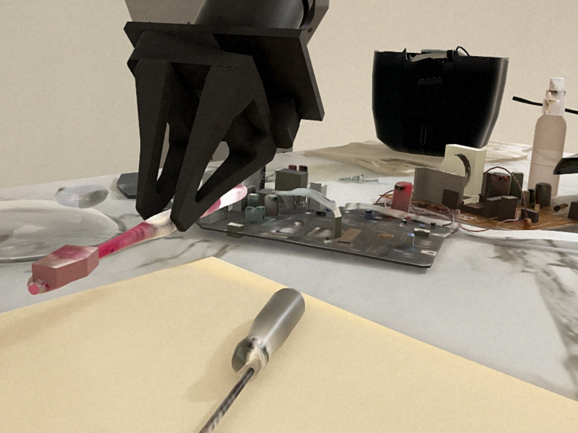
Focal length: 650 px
Straight-line distance, the pink toothbrush at (55,272) to the black appliance housing at (431,118): 71 cm.
For the pink toothbrush at (55,272) versus the screwdriver at (274,325), the deeper object is the screwdriver.
Measured from the camera, the black appliance housing at (431,118) is 88 cm away.
Behind the surface at (106,392), at a greater camera distance, sits the surface at (218,13), by 9 cm.
Looking at the surface at (320,101) and the surface at (240,86), the camera sits closer to the surface at (240,86).
Of the two, the surface at (15,388) and the surface at (183,192), the one nearest the camera is the surface at (15,388).
